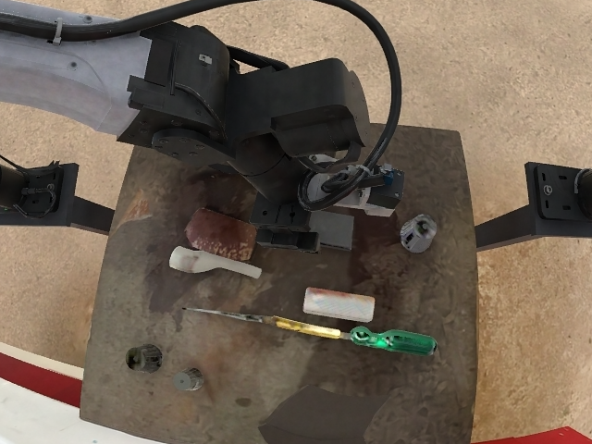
A ruler laid along the reddish-brown block located at (x=234, y=238) would read about 10.9 centimetres.
The true width of the reddish-brown block located at (x=234, y=238) is 6.1 centimetres.
The z-distance from the camera to the dark grey curved strip is 23.8 centimetres.
Looking at the green handled screwdriver and the reddish-brown block located at (x=234, y=238), what sits nearer the lens is the green handled screwdriver.
